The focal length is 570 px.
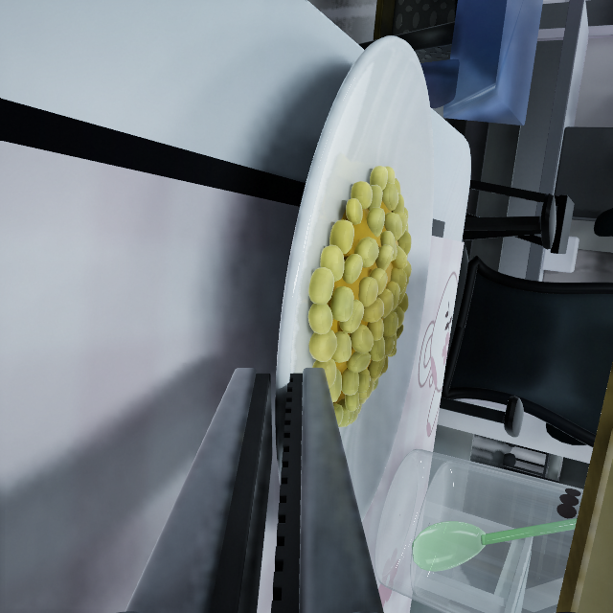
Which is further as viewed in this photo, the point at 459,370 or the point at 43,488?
the point at 459,370

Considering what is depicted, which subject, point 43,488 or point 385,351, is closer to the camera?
point 43,488

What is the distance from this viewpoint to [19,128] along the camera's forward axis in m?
0.09

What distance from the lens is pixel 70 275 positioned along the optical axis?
10.0 cm

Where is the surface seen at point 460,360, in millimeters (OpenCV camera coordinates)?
(498, 175, 1849)

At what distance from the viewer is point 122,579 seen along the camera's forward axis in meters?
0.12

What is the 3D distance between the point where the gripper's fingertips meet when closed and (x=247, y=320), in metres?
0.04

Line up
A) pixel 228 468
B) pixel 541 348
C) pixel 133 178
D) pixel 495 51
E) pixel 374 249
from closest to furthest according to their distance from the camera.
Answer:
pixel 228 468
pixel 133 178
pixel 374 249
pixel 495 51
pixel 541 348

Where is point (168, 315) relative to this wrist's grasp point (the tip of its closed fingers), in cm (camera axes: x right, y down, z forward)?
(-2.5, -2.2, 0.4)

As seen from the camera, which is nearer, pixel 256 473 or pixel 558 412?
pixel 256 473

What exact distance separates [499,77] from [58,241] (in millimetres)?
1308

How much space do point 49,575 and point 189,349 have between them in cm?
5.2

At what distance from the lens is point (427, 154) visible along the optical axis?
22.2 cm

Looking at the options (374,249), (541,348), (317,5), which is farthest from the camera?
(541,348)

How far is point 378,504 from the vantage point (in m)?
0.29

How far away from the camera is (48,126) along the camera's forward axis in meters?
0.09

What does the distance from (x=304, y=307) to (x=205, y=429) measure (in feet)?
0.13

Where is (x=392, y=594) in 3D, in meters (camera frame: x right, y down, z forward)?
(0.051, 0.171, 0.339)

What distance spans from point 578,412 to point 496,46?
3.646 feet

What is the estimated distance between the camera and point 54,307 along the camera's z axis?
9.8cm

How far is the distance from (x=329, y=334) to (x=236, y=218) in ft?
0.13

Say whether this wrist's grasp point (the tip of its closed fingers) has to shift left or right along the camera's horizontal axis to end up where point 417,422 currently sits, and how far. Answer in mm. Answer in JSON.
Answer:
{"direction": "right", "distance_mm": 69}

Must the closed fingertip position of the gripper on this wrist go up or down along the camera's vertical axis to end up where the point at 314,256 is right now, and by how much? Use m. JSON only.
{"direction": "up", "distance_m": 0.037}

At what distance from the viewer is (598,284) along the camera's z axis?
180.3 cm

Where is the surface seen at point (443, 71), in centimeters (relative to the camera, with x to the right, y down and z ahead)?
(28.0, -47.9, 116.4)

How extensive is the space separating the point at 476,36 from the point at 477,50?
0.089 ft

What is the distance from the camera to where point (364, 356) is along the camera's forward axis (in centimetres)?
16.8
